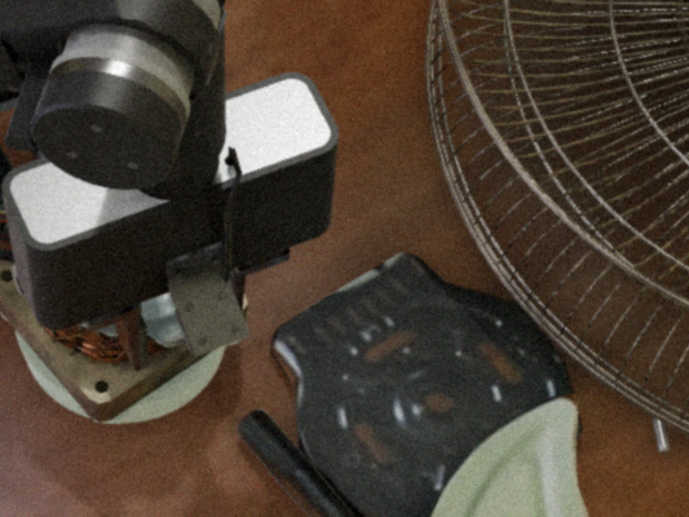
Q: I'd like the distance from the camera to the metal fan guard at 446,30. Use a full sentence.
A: Measured from the camera, the metal fan guard at 446,30 is 152 cm away.
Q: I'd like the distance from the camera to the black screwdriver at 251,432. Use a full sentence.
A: Measured from the camera, the black screwdriver at 251,432 is 152 cm away.
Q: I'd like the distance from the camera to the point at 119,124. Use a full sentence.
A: Measured from the camera, the point at 119,124 is 115 cm away.
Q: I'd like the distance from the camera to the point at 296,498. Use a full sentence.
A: Measured from the camera, the point at 296,498 is 151 cm away.
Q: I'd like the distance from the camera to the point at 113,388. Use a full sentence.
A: Measured from the camera, the point at 113,388 is 149 cm away.
